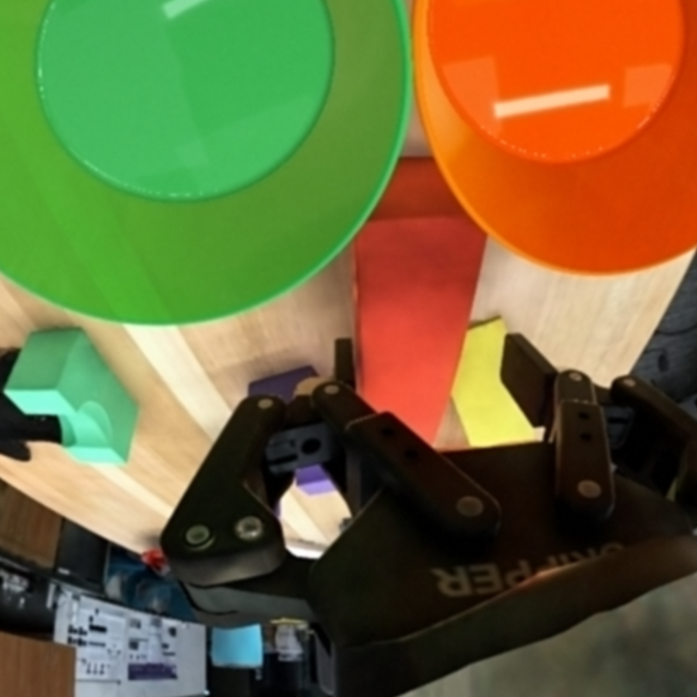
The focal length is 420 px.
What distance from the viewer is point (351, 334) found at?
19.1cm

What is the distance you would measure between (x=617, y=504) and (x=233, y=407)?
0.20 meters

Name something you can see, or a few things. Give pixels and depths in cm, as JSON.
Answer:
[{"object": "green block", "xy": [89, 404], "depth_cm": 18.4}, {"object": "orange bowl", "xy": [631, 40], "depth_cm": 8.5}]

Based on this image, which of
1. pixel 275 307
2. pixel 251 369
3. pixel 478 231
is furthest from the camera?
pixel 251 369

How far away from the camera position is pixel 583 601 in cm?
3.2

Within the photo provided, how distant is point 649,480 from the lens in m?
0.10

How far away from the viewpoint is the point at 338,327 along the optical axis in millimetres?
187

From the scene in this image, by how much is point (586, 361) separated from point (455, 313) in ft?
0.47

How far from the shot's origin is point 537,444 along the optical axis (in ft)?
0.30

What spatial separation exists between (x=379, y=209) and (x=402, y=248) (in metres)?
0.01

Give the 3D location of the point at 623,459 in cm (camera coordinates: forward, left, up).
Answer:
(11.1, -8.8, -3.6)

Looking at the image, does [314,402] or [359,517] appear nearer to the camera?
[359,517]

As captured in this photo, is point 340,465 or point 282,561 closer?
point 282,561

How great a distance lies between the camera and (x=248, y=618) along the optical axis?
0.242 feet

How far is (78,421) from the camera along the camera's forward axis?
0.19 meters

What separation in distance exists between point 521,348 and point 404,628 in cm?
11.4

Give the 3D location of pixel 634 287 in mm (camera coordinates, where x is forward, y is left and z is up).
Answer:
(176, -145, 31)

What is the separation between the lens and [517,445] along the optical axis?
0.306 ft
